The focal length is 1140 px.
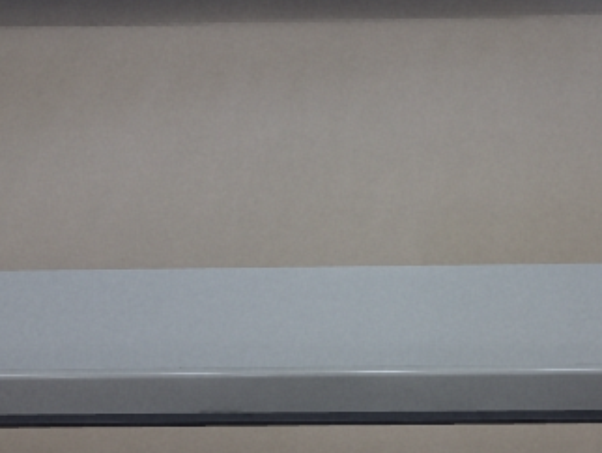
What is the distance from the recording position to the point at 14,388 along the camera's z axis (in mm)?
128

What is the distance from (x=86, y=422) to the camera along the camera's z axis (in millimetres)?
128

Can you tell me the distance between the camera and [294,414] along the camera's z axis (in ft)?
0.414

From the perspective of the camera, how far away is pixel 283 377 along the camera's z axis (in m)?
0.124

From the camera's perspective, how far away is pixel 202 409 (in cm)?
12.8

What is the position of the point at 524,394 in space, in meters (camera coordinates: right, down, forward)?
(0.024, 0.018, 0.123)

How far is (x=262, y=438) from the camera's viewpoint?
197mm

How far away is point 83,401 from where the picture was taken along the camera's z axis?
0.421 feet

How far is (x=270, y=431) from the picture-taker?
0.649 ft

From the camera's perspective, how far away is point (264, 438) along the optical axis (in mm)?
196
